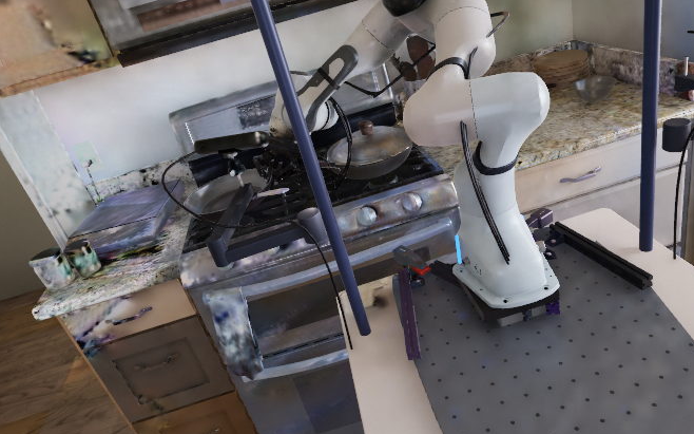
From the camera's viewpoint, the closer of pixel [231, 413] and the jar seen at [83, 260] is the jar seen at [83, 260].
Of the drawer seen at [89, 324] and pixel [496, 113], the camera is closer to pixel [496, 113].
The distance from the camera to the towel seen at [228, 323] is one hundred thirty centimetres.
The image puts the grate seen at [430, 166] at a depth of one hundred forty-one centimetres.
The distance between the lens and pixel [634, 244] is one hundred four centimetres.
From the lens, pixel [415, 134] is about eighty-nine centimetres away.
